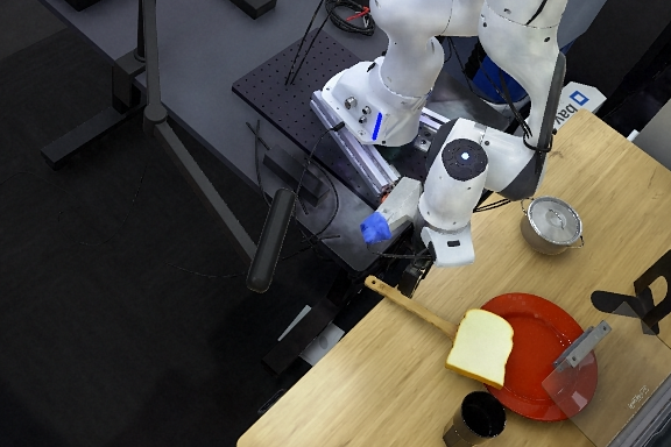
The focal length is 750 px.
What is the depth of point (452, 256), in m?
1.182
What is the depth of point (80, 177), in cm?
229.6
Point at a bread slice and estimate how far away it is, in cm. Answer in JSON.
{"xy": [486, 345], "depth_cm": 139.1}
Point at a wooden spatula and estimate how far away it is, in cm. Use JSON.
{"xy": [451, 333], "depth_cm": 141.9}
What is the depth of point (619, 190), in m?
1.758
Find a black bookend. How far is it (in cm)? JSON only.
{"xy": [666, 263], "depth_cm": 149.5}
